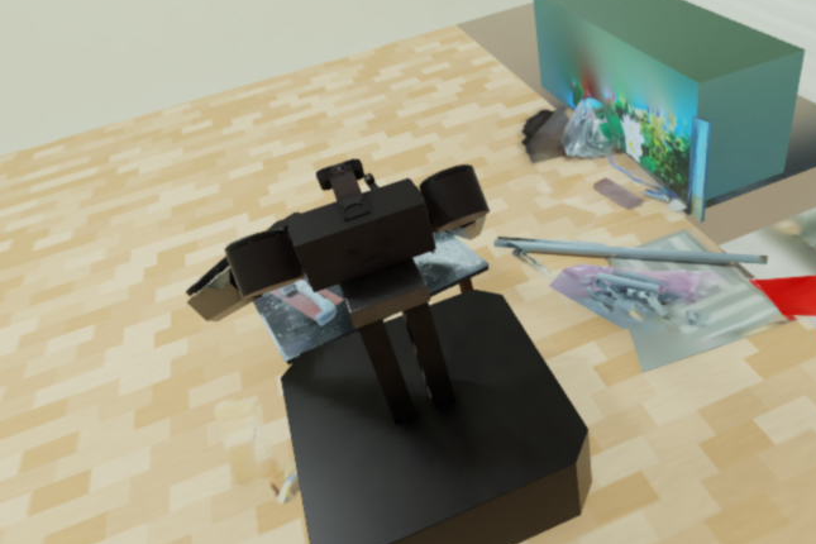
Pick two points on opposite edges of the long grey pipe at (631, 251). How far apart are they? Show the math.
Physical size ≈ 89.0 cm
Opposite edges: (493, 242), (767, 260)
Size in pixels = √((767 - 493)² + (260 - 242)²) = 275 px
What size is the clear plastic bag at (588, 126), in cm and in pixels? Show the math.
Physical size ≈ 24.3 cm
Opposite edges: (588, 96), (588, 157)
Size in pixels = 157 - 96 = 61 px
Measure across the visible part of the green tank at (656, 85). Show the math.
Physical size ≈ 63.2 cm
Opposite edges: (628, 155), (690, 2)
Size in pixels = √((690 - 628)² + (155 - 2)²) = 165 px
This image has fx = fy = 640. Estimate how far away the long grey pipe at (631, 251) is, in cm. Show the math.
Depth = focal length × physical size / size in pixels = 640 × 89.0 / 275 = 207.1 cm
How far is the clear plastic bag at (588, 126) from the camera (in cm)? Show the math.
Depth = focal length × physical size / size in pixels = 640 × 24.3 / 61 = 255.0 cm
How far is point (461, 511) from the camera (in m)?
1.253
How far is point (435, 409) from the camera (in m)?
1.450
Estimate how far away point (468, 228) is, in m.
1.460
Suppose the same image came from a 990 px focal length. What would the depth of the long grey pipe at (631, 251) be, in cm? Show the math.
Depth = focal length × physical size / size in pixels = 990 × 89.0 / 275 = 320.4 cm
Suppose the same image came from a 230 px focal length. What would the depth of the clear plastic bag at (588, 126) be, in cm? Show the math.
Depth = focal length × physical size / size in pixels = 230 × 24.3 / 61 = 91.6 cm
